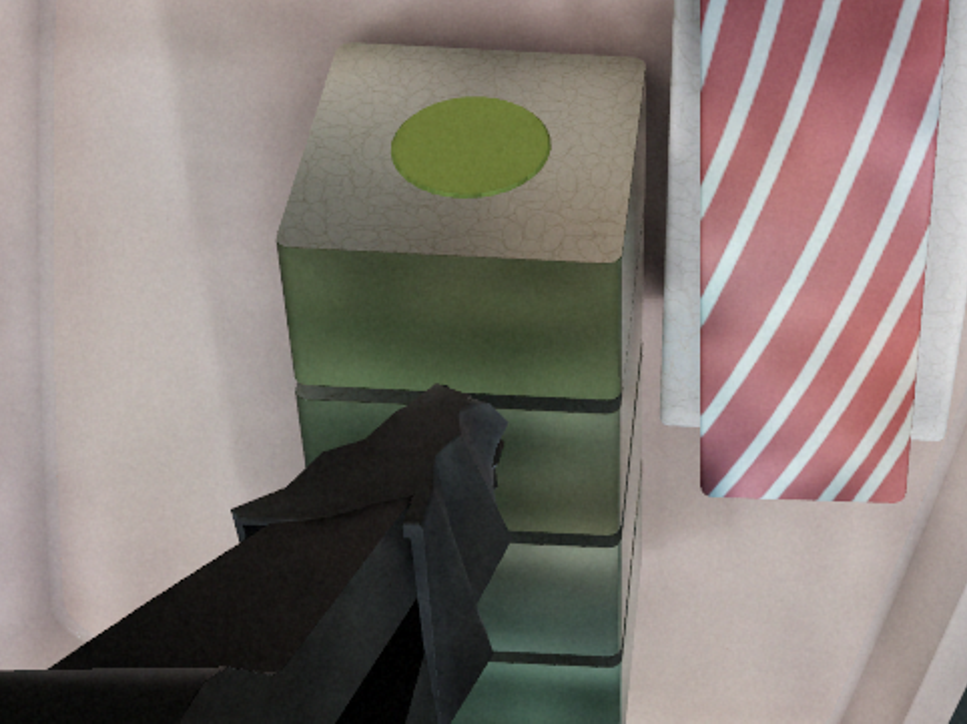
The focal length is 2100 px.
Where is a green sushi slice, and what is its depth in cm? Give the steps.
Position in the image: (522, 221)
Edge pixels: (285, 211), (641, 229)
Size in pixels = √((641 − 285)² + (229 − 211)²) = 356 px
Physical size ≈ 4.0 cm
Distance = focal length × physical size ÷ size in pixels = 2100 × 4.0 ÷ 356 = 23.6 cm
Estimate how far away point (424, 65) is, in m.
0.255
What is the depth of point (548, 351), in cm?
23.7
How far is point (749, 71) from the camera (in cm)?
21.7
